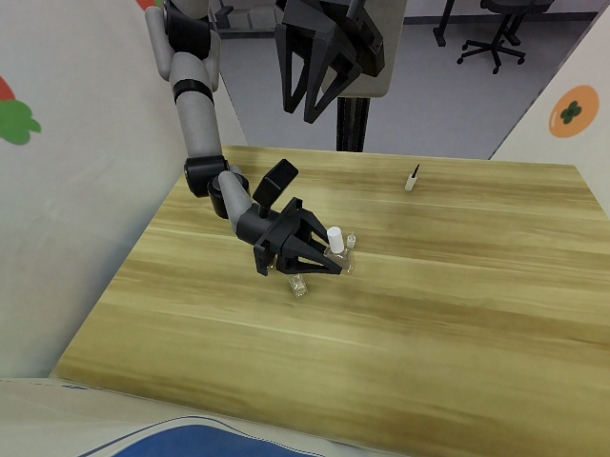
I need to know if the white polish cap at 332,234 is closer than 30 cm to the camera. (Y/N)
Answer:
Y
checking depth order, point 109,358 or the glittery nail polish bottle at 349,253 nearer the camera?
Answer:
the glittery nail polish bottle at 349,253
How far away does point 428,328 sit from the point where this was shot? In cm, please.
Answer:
36.0 cm
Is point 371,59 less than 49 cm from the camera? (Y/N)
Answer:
Y
